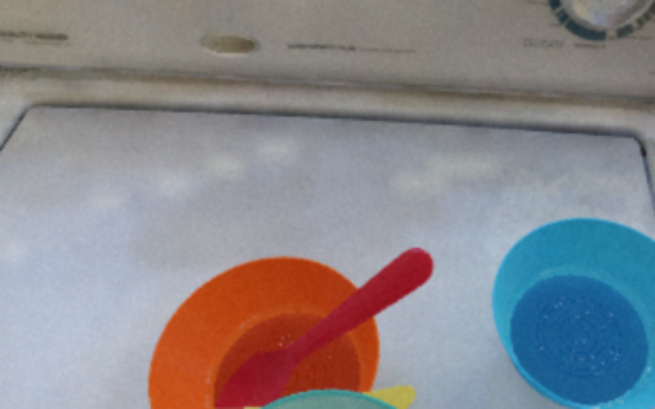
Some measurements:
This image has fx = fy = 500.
[request] Depth estimate for the blue bowl @ (613, 342), please. Use inches.
[reply] 10.9 inches
[request] Tell me the distance from the camera to point (62, 43). Use inches.
[reply] 18.5 inches
[request] Between the red utensil @ (255, 384) and point (405, 68), how much farther out is the latter? Use inches.
[reply] 3.8 inches
[request] is point (304, 249) behind point (166, 130) depth-wise
Write 1 for yes and 0 for no.
[reply] 0
[request] what is distance of point (140, 297) to the camera
Use inches.
[reply] 14.4 inches
